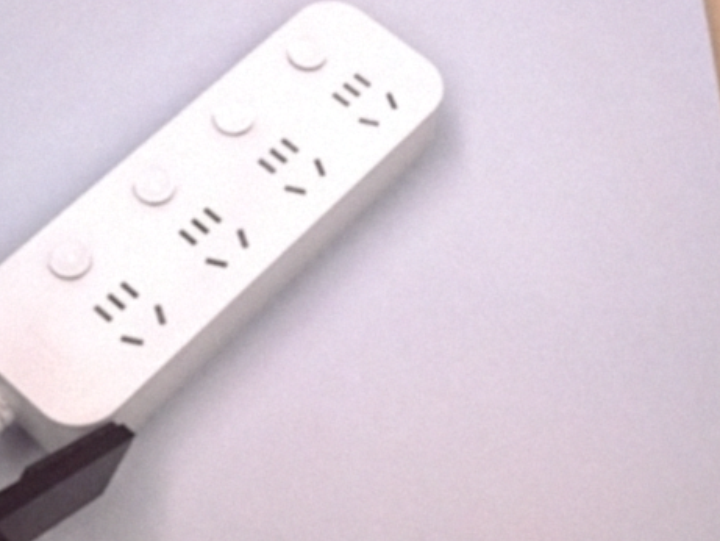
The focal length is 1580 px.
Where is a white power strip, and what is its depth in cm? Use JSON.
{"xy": [194, 249], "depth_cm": 55.6}
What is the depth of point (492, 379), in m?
0.571
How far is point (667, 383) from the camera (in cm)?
57.6
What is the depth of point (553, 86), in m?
0.646
